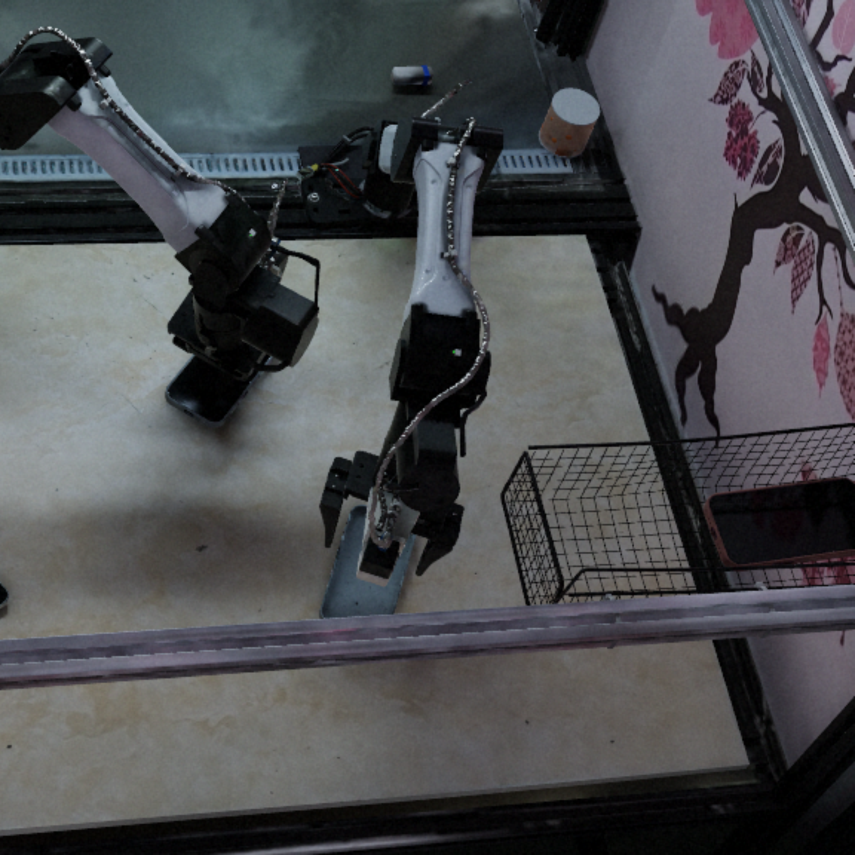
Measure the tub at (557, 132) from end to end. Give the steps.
True size: about 8.7 cm
Endpoints: (554, 155), (582, 90)
Size in the image = sqrt((582 - 554)^2 + (155 - 90)^2) = 71 px
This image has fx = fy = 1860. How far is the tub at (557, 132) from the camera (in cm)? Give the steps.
Depth = focal length * true size / size in the image = 1860 * 8.7 / 71 = 227.9 cm
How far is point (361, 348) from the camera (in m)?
2.12
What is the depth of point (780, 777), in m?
1.95
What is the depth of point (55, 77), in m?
1.74
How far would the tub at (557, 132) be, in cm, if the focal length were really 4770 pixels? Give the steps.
Depth = focal length * true size / size in the image = 4770 * 8.7 / 71 = 584.5 cm
